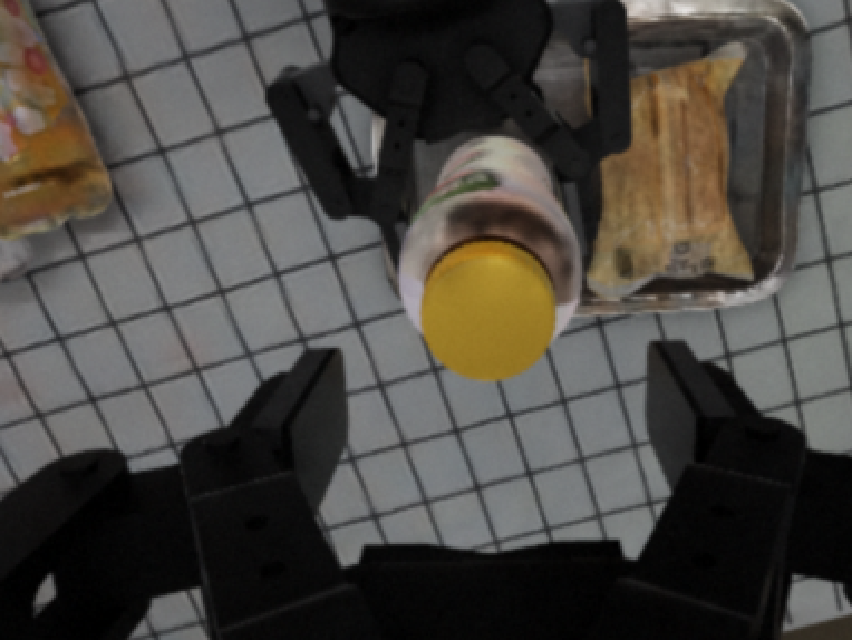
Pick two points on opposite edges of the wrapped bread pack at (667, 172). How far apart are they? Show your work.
Physical span ≈ 12.4 cm
Edge pixels: (666, 69), (670, 276)
Apparent span = √((670 − 666)² + (276 − 69)²) = 207 px
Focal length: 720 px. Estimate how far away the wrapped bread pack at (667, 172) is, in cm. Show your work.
Distance from the camera = focal length × physical span ÷ apparent span = 720 × 12.4 ÷ 207 = 43.1 cm
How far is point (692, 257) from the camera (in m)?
0.439
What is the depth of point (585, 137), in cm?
28.8
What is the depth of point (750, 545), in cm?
7.5
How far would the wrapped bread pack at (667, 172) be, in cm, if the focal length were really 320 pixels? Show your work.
Distance from the camera = focal length × physical span ÷ apparent span = 320 × 12.4 ÷ 207 = 19.2 cm
